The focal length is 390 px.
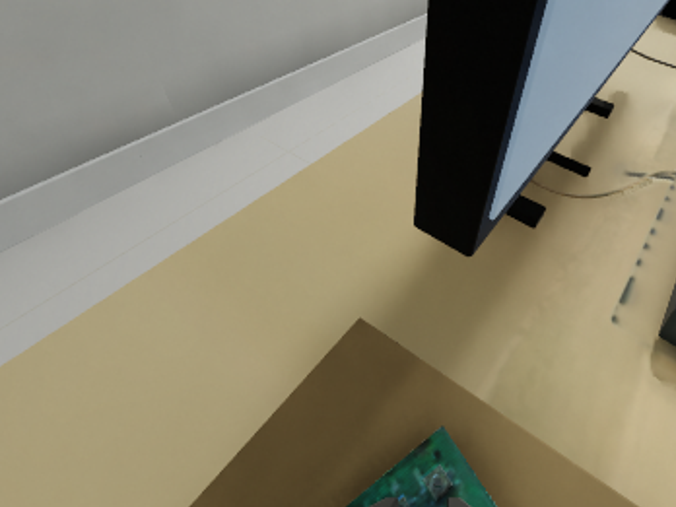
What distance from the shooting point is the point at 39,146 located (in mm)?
770

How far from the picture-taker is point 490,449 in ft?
0.35

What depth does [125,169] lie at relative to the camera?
86.9 centimetres

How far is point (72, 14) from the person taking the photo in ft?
2.24

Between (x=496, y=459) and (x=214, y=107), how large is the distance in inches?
36.70

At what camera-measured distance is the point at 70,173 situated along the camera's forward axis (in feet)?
2.67

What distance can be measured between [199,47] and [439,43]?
2.842 feet

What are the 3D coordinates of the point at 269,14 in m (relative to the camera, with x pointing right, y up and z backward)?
(-0.120, 0.534, -0.866)

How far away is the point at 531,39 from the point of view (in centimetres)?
6.7

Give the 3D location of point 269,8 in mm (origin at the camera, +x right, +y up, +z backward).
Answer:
(-120, 543, -858)

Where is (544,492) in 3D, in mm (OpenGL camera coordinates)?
(58, -63, -99)

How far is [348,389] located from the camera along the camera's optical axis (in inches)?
4.94

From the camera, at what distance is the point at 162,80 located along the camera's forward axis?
0.82 metres

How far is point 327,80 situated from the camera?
3.509ft
